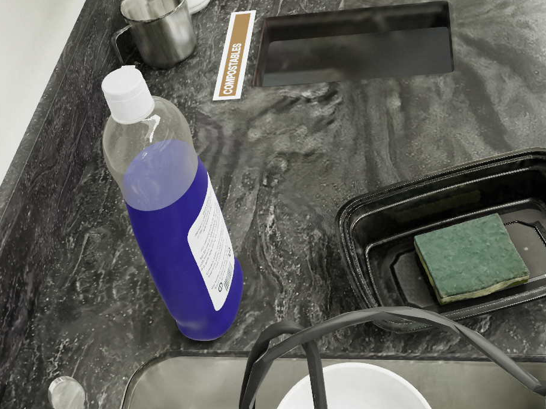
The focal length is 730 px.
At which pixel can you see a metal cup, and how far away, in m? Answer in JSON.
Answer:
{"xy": [146, 11], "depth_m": 0.962}

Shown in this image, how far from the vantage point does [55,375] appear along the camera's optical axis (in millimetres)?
666

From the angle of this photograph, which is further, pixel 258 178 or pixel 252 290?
pixel 258 178

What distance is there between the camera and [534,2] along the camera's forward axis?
2.966 feet

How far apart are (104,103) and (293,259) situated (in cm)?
34.8

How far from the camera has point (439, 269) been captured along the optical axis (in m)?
0.647

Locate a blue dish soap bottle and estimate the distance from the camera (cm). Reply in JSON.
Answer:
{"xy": [166, 158], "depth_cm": 50.7}

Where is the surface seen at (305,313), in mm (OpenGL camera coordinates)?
(29, -99, -666)

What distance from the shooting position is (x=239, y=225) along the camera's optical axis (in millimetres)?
748

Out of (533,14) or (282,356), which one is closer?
(282,356)

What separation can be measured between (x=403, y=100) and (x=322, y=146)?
0.356 ft

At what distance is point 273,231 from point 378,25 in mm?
384

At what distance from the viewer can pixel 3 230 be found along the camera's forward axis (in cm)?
66.6

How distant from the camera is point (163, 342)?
2.200 ft

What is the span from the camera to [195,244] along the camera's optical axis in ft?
1.866

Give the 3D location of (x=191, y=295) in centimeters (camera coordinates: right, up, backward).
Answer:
(-6.5, -7.4, -59.0)

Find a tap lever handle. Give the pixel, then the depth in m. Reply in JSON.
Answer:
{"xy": [65, 394], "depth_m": 0.541}

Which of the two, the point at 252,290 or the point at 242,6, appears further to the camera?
the point at 242,6

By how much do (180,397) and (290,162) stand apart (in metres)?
0.271

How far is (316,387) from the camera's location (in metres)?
0.314
